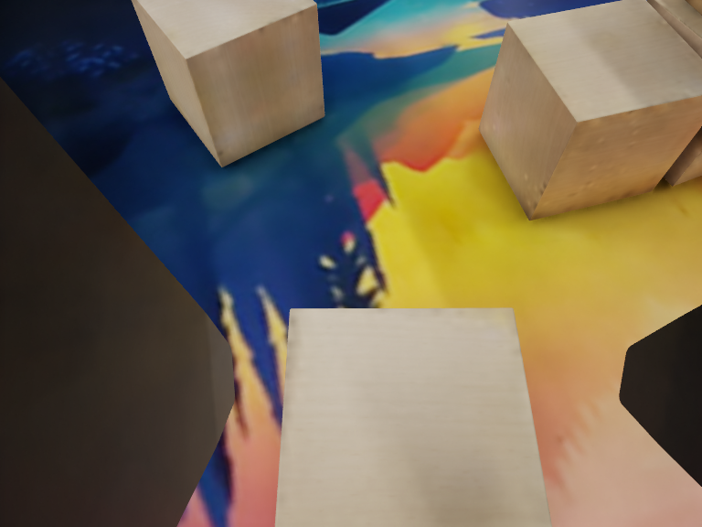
<question>Which one is less deep in the scene, point (556, 180) or point (161, 448)?
a. point (556, 180)
b. point (161, 448)</question>
<answer>b</answer>
<question>Point (688, 512) farther than point (666, 334) by?
a. 13.4 cm
b. 2.8 cm
c. 4.8 cm
d. 8.0 cm</question>
<answer>d</answer>
<question>What's the z-distance of point (660, 248) from the camera?
a. 72.3 cm
b. 21.7 cm
c. 39.6 cm
d. 11.9 cm</question>
<answer>b</answer>
